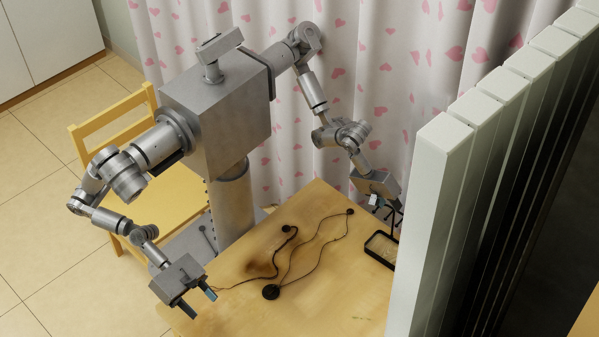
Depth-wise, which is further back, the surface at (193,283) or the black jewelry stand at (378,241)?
black jewelry stand at (378,241)
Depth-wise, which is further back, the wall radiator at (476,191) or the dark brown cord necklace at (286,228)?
dark brown cord necklace
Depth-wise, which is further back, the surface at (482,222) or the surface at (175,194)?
surface at (175,194)
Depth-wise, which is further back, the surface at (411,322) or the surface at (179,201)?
surface at (179,201)
